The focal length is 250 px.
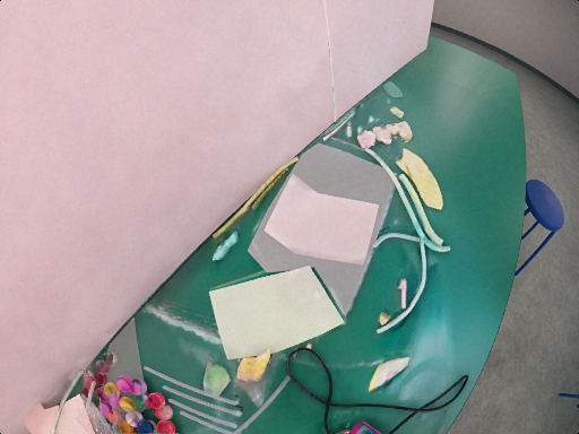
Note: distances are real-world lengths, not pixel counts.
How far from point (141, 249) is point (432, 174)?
648 mm

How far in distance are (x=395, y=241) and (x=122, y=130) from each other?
490mm

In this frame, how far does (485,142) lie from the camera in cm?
59.4

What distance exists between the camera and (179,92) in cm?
28.4

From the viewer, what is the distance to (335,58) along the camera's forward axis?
0.505 metres

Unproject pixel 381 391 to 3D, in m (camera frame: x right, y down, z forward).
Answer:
(0.148, 0.281, 0.312)

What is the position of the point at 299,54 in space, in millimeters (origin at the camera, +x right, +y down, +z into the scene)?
(19, -317, 414)

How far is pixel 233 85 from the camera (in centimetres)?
34.8

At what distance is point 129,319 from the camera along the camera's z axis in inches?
16.16

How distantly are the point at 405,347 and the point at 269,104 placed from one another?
0.498 meters

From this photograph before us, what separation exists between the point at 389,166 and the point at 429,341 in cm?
40.2

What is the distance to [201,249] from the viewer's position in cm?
48.8

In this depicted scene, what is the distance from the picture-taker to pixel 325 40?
0.441m

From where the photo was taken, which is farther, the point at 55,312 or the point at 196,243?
the point at 196,243

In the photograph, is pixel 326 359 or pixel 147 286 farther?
pixel 147 286

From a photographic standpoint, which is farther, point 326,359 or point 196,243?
point 196,243

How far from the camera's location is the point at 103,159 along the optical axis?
9.68 inches

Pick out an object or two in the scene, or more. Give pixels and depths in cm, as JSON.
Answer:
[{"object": "yellow scrap", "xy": [256, 370], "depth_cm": 34.1}, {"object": "pipe cleaner", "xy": [413, 192], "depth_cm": 49.6}, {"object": "pale pink rectangle", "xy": [331, 200], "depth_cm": 51.0}, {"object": "paper scrap", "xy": [382, 371], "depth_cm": 32.8}, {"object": "light green paper sheet", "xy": [281, 315], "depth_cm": 40.0}]
